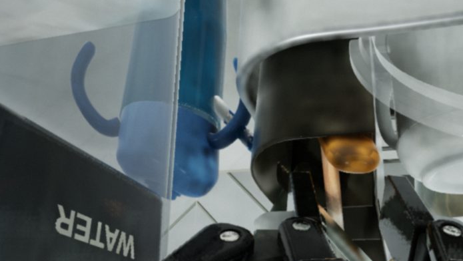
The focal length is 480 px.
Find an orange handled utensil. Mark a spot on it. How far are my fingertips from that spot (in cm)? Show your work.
Where the fingertips would meet: at (343, 198), depth ~ 17.2 cm
Orange handled utensil: at (365, 152), depth ~ 16.5 cm
Forward = object depth - fingertip depth = 16.5 - 17.2 = -0.7 cm
Right of the fingertips ~ 0.7 cm
Down from the fingertips ~ -1.6 cm
Straight-line distance = sqrt(forward**2 + right**2 + down**2) = sqrt((-0.7)**2 + 0.7**2 + (-1.6)**2) = 1.9 cm
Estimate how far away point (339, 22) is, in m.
0.179
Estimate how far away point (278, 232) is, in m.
0.124
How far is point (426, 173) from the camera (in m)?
0.249
